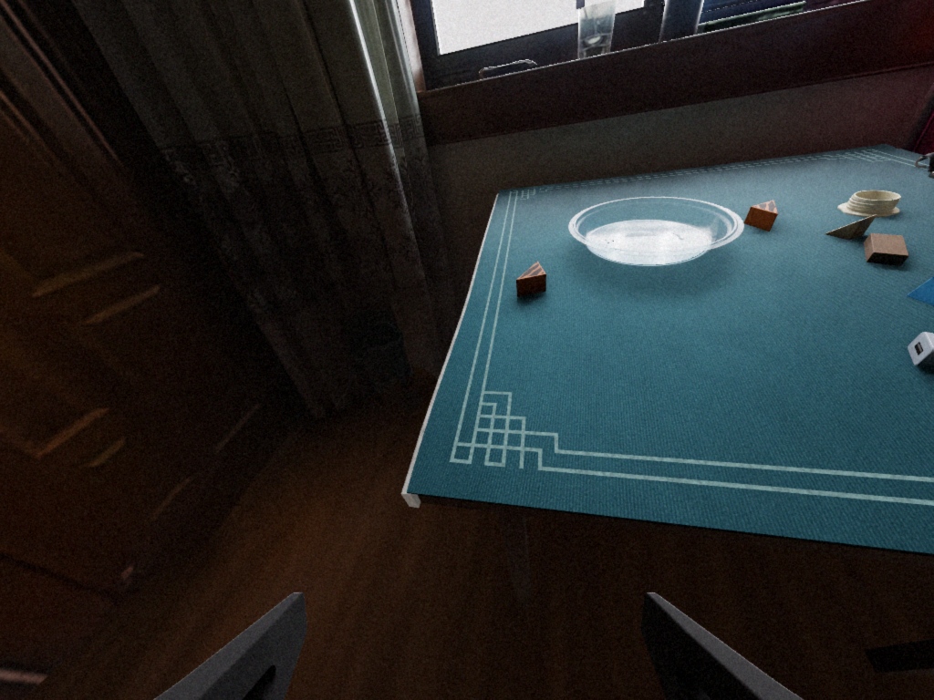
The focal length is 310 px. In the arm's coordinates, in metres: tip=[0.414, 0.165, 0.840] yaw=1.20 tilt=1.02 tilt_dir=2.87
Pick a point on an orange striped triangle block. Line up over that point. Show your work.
Orange striped triangle block: at (534, 278)
Going straight down, the gripper lands at: (530, 688)
Error right in the picture ≈ 0.076 m
Error up in the picture ≈ 0.363 m
Picture right, in the arm's axes = (cos(yaw), sin(yaw)) = (cos(1.20), sin(1.20)) = (0.362, 0.932)
Picture up, in the arm's axes = (-sin(yaw), cos(yaw)) = (-0.932, 0.362)
Move = error right · picture right + error up · picture up = 0.076 · (0.362, 0.932) + 0.363 · (-0.932, 0.362) = (-0.311, 0.202) m
Target = tip + move = (0.414, 0.165) + (-0.311, 0.202) = (0.103, 0.367) m
Distance to move = √((-0.311)² + 0.202²) = 0.371 m
Lined up before moving (within 0.02 m)? 0.371 ≥ 0.02, so no
